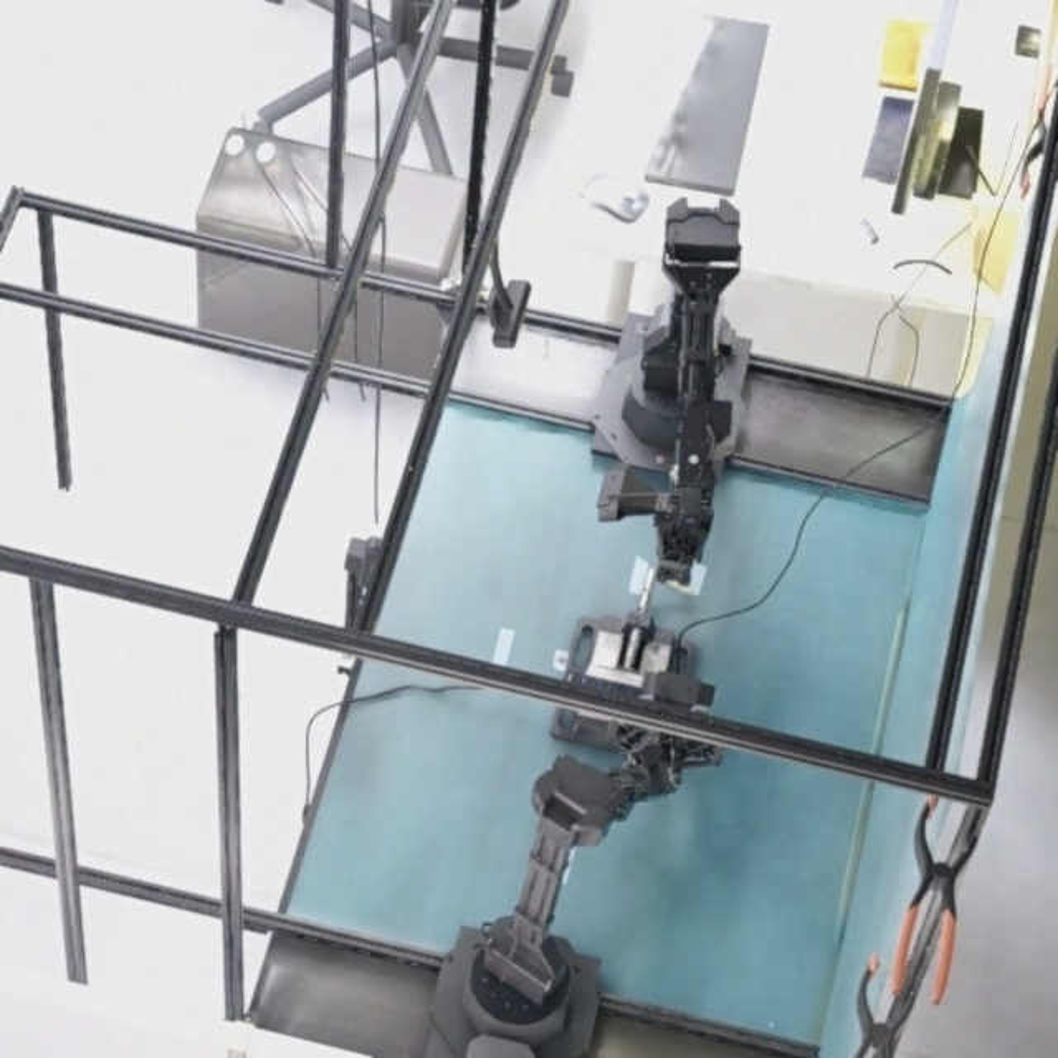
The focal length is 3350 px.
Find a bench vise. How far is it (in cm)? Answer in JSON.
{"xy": [609, 652], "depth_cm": 445.6}
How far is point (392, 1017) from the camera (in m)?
4.18
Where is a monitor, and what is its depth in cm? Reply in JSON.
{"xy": [895, 157], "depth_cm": 502.2}
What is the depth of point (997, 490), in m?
3.44
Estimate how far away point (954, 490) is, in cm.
455.2
